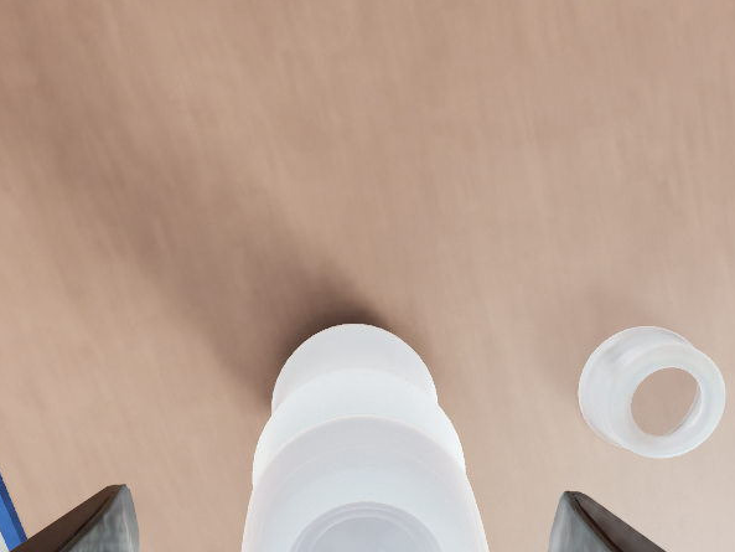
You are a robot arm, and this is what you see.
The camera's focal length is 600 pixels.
Straight-line range from the fingertips to pixel <20, 146>: 16.8 cm.
Straight-line range from the fingertips to pixel <731, 5>: 20.1 cm.
